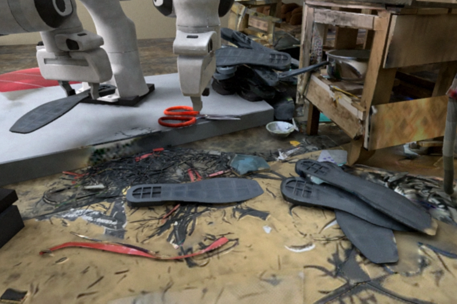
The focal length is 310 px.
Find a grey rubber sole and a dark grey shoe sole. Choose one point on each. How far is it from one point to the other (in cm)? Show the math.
Grey rubber sole: pixel (199, 188), depth: about 66.7 cm
Dark grey shoe sole: pixel (341, 180), depth: about 65.4 cm
Difference across the image: about 30.0 cm
Depth difference = 66.7 - 65.4 = 1.3 cm
Distance = sqrt(difference across the image^2 + depth difference^2) = sqrt(30.0^2 + 1.3^2) = 30.0 cm
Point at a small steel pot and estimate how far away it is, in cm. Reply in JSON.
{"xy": [348, 63], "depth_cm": 80.1}
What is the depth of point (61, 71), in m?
0.743
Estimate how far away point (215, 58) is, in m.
0.743
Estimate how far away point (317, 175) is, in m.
0.660
